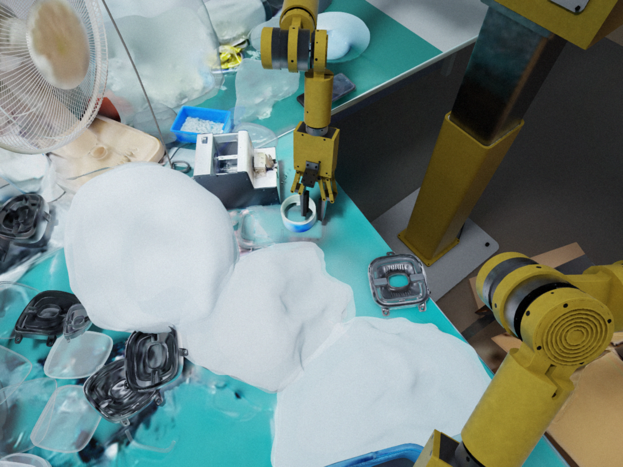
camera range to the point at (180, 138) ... 42.1 inches
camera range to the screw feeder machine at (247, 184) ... 34.5 inches
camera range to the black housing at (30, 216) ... 36.3 inches
